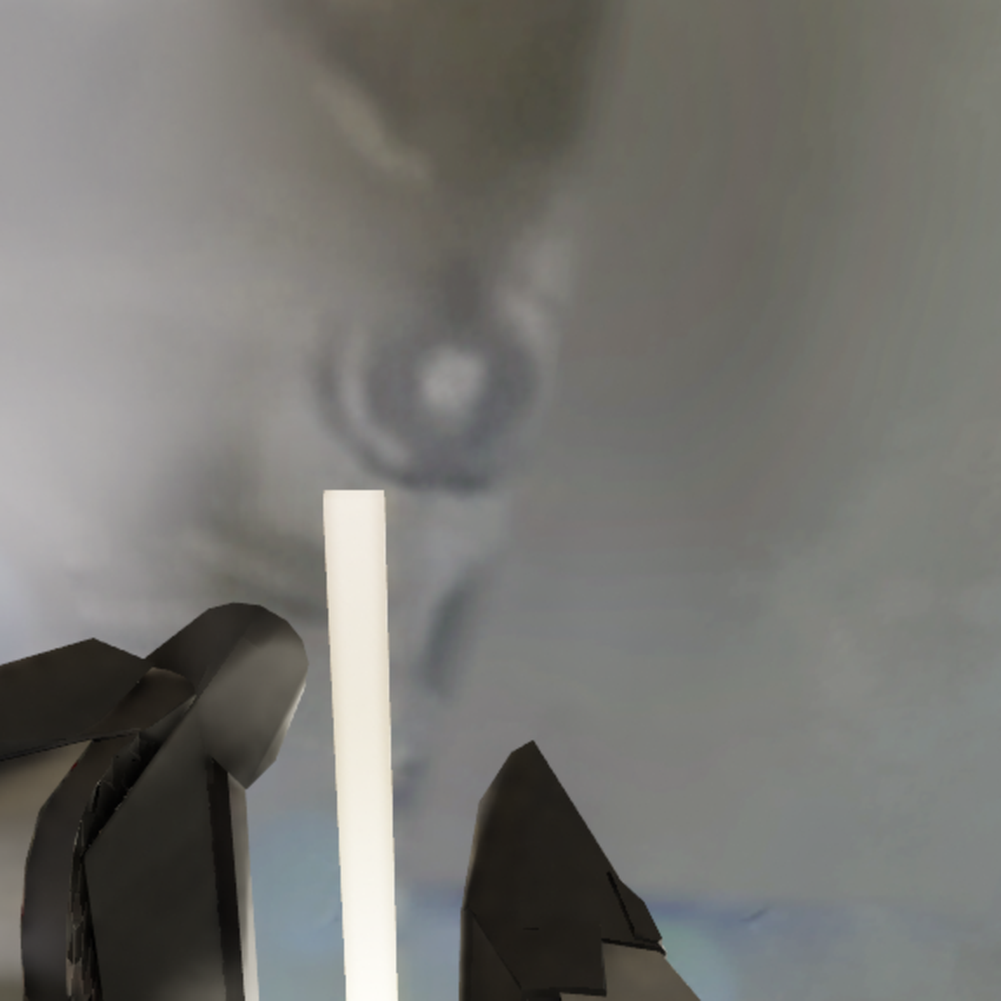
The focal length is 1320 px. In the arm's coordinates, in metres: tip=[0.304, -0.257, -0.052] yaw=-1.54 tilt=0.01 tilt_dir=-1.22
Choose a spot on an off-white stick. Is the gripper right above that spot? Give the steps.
Off-white stick: pixel (365, 935)
Spot straight below the gripper: (391, 760)
Gap right in the image ~ -0.004 m
Gap up in the image ~ -0.021 m
Image right, in the arm's axes = (cos(yaw), sin(yaw)) = (cos(-1.54), sin(-1.54)) = (0.031, -1.000)
Image up, in the arm's axes = (-sin(yaw), cos(yaw)) = (1.000, 0.031)
Move = gap right * image right + gap up * image up = -0.004 * (0.031, -1.000) + (-0.021) * (1.000, 0.031) = (-0.021, 0.003) m
Goal = tip + move = (0.304, -0.257) + (-0.021, 0.003) = (0.283, -0.254) m
Distance to move = sqrt((-0.021)**2 + 0.003**2) = 0.021 m
Lined up (within 0.02 m)? 0.021 >= 0.02, so no
